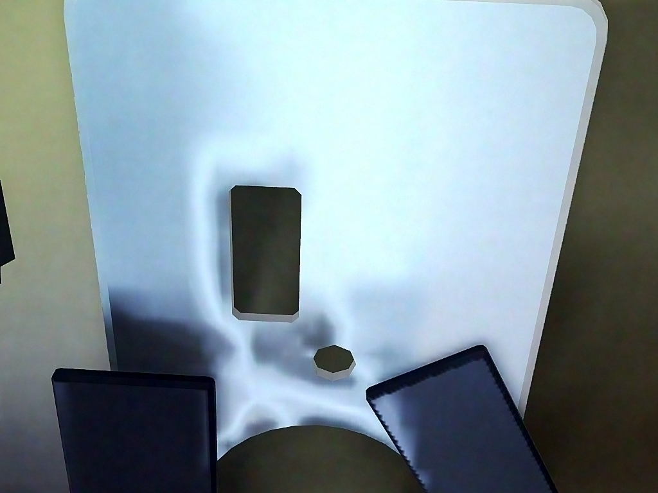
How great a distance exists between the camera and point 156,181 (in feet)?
0.312

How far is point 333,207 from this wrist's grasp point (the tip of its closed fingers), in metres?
0.016

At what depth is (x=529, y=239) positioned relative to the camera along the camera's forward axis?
98mm

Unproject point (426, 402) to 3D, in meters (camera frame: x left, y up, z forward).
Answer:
(-0.015, -0.024, 0.108)

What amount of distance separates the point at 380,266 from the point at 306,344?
18mm

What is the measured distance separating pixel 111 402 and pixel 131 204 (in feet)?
0.109

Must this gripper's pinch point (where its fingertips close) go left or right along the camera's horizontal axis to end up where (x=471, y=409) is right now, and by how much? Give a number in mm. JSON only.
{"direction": "right", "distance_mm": 20}

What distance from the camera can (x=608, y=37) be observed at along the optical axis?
0.124m

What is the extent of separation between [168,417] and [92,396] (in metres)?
0.012

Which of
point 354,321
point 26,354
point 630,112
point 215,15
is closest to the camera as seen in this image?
point 215,15

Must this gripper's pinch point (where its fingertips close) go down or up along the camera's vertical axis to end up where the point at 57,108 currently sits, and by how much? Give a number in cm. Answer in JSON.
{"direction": "up", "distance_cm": 1.9}

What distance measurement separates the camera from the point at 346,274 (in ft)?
0.332

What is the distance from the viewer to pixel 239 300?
151 millimetres

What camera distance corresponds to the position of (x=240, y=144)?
92 mm

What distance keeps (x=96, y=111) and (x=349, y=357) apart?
0.284 feet

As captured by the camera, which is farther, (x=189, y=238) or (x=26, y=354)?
(x=26, y=354)

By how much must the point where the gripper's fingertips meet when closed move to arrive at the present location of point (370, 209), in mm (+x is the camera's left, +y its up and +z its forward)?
(-4, -2, 16)

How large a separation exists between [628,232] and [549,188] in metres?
0.057

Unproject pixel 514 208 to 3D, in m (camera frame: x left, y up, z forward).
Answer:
(-0.025, 0.005, 0.096)

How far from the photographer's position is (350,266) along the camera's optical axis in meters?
0.100

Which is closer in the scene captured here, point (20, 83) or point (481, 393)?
point (481, 393)

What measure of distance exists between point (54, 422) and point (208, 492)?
68 mm

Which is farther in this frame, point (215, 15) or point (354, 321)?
point (354, 321)

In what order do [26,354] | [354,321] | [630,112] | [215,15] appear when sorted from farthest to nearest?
[26,354], [630,112], [354,321], [215,15]

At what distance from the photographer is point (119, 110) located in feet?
0.297

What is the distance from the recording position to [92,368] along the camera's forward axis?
6.34 inches

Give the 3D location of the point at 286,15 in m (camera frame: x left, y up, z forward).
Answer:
(0.005, 0.028, 0.084)
